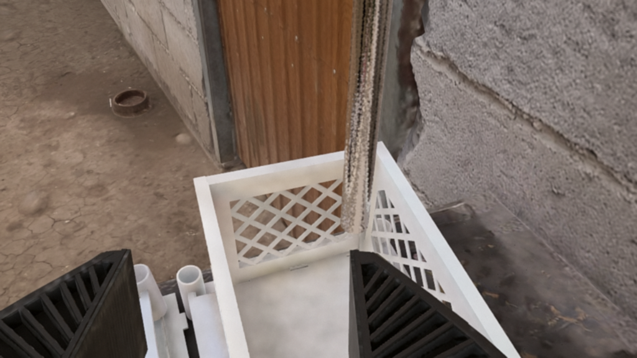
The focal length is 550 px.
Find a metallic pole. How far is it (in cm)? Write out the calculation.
Location: (359, 160)
Endpoints: (346, 115), (380, 117)
Apparent size = sqrt((380 - 346)^2 + (117 - 115)^2) = 34 px
Actual size: about 1.5 cm
Distance from the camera = focal length * actual size / apparent size = 550 * 1.5 / 34 = 24.3 cm
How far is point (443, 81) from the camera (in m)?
0.61
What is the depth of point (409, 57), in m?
0.67
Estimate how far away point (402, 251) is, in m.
0.53
